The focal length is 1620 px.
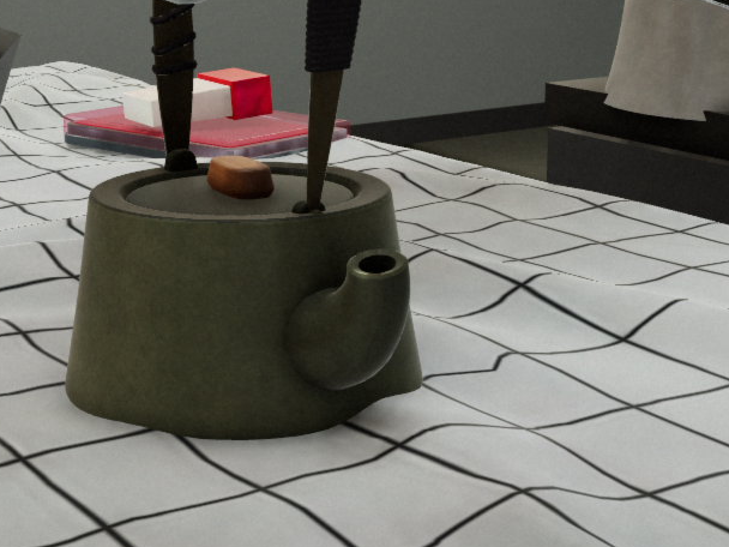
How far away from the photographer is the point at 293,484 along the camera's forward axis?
1.204ft

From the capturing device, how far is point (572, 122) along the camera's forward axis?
2.867ft

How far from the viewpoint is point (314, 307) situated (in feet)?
1.295

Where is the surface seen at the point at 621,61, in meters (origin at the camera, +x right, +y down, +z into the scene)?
(0.132, -0.109, 0.837)

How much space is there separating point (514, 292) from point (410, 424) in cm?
13.2

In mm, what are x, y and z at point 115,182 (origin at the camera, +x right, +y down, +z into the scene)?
(-67, -24, 438)

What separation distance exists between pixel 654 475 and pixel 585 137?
493mm

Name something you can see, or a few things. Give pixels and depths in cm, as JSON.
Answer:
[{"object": "dark green kettle", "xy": [336, 342], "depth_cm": 38.7}]

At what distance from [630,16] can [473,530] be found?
546 mm

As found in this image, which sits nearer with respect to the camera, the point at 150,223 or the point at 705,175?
the point at 150,223

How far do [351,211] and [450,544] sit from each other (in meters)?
0.104

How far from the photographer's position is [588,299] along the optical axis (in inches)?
19.74

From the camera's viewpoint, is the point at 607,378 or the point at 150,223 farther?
the point at 607,378

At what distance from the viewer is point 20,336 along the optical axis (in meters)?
0.476

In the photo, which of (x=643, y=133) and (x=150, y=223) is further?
(x=643, y=133)

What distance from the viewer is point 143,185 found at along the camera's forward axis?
444 millimetres

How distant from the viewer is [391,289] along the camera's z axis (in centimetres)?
37.9

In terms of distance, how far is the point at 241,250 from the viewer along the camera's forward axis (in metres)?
0.393
